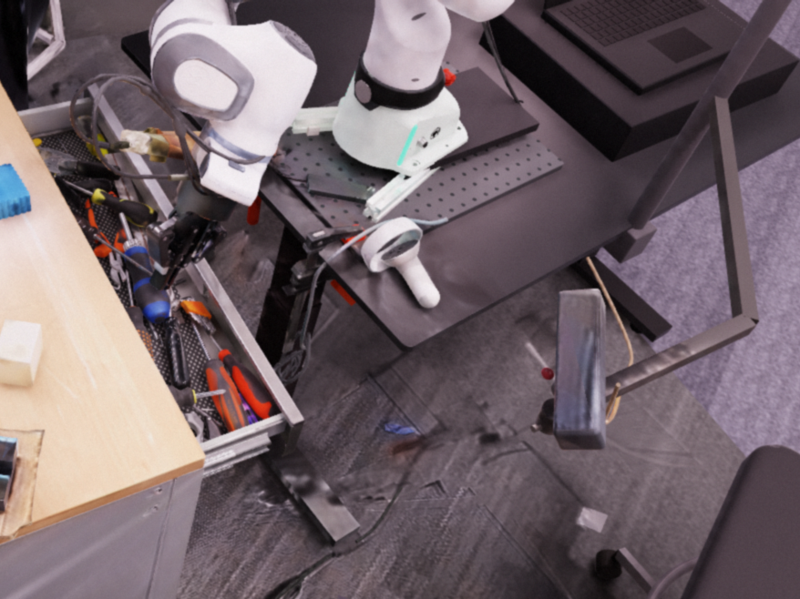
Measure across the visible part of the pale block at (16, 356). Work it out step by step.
Real size ~ 6.7 cm
Endpoints: (13, 384), (22, 321)
Apparent size = sqrt((22 - 13)**2 + (384 - 321)**2) = 64 px
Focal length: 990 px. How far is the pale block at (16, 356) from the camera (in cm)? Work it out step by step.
Distance from the camera = focal length * real size / apparent size = 990 * 6.7 / 64 = 103.6 cm
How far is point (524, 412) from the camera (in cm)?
227.0
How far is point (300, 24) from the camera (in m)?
1.798
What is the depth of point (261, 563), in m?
1.932
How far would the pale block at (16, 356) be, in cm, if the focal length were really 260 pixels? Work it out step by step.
Distance from the camera = focal length * real size / apparent size = 260 * 6.7 / 64 = 27.2 cm
